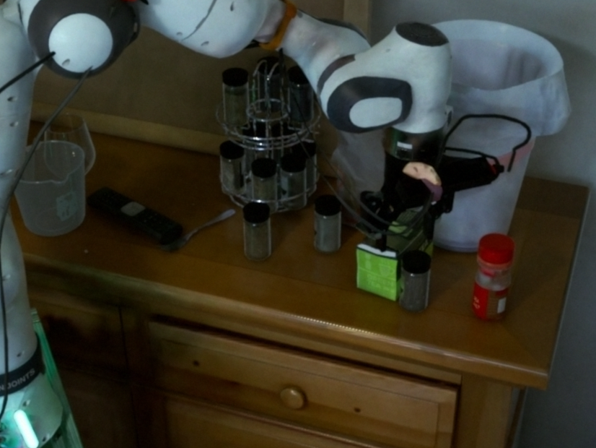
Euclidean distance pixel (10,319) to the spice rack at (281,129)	0.62 meters
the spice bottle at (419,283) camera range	1.61 meters
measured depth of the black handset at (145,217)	1.81 meters
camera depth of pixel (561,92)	1.59 meters
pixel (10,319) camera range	1.36 meters
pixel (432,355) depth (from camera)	1.59 meters
